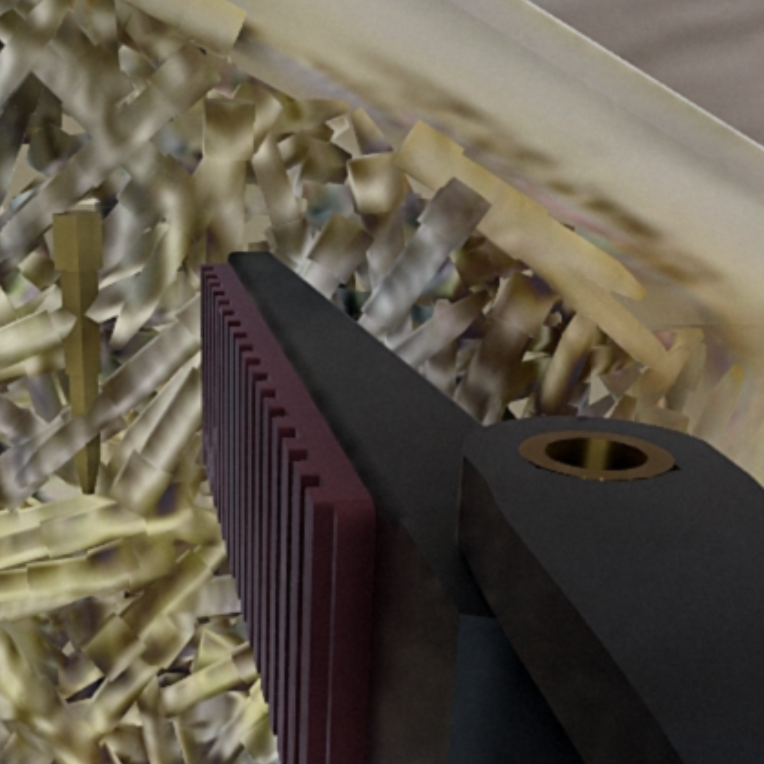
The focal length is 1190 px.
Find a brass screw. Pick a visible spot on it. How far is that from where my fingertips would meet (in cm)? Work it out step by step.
Where the fingertips would meet: pixel (79, 371), depth ≈ 12.3 cm
Brass screw: pixel (82, 225), depth ≈ 13.0 cm
Forward = object depth − fingertip depth = 13.0 − 12.3 = 0.7 cm
Right of the fingertips ≈ 0.0 cm
Down from the fingertips ≈ -1.7 cm
Straight-line distance = √(forward² + right² + down²) = √(0.7² + 0.0² + (-1.7)²) = 1.8 cm
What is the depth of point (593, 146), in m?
0.123
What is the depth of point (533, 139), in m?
0.127
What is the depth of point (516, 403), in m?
0.173
